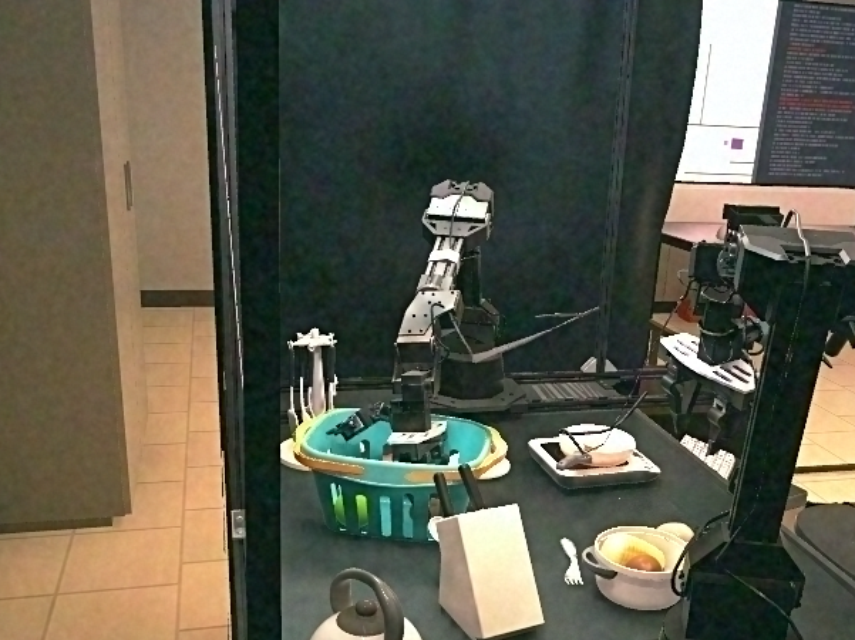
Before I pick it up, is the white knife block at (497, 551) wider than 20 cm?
No.
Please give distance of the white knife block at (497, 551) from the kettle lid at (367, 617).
distance from the white knife block at (497, 551) to the kettle lid at (367, 617) is roughly 17.6 cm
